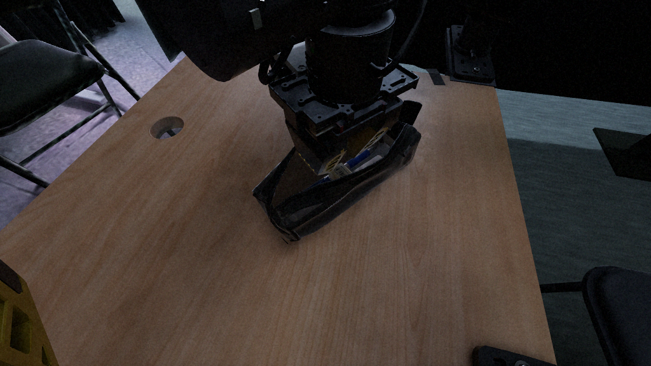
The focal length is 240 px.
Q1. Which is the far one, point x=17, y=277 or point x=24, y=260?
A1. Point x=24, y=260 is the more distant one.

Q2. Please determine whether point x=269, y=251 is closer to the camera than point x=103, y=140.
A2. yes

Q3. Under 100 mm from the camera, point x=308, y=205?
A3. no

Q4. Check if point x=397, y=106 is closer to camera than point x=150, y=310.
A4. yes

